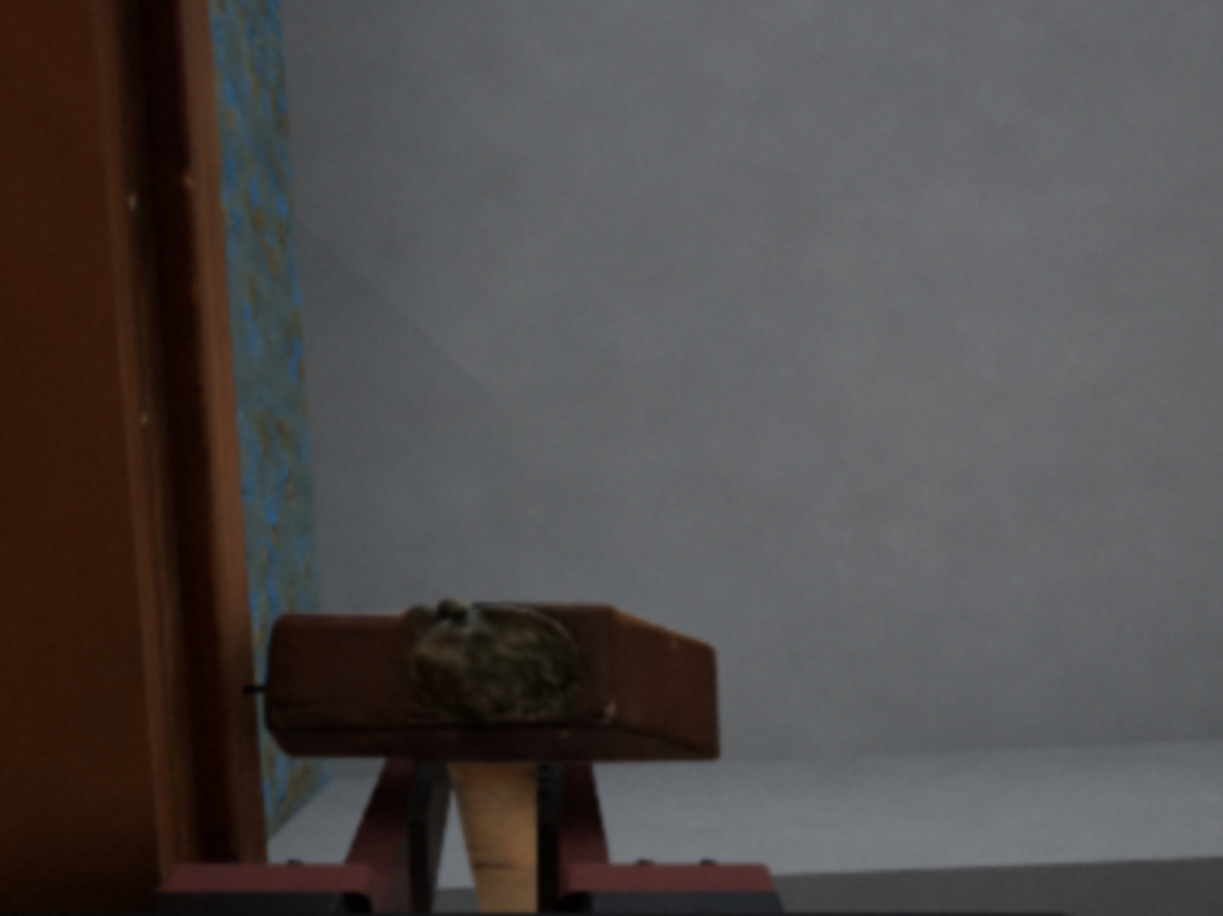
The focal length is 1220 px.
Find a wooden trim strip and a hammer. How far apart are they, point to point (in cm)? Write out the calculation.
Wooden trim strip: pixel (206, 520), depth ≈ 17.2 cm
Hammer: pixel (625, 669), depth ≈ 17.8 cm
Offset across the image ≈ 6.3 cm
Depth offset = 17.8 - 17.2 = 0.6 cm
Straight-line distance = sqrt(offset across the image^2 + depth offset^2) = sqrt(6.3^2 + 0.6^2) = 6.3 cm
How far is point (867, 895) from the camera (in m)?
1.784
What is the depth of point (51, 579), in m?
0.162
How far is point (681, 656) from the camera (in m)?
0.188
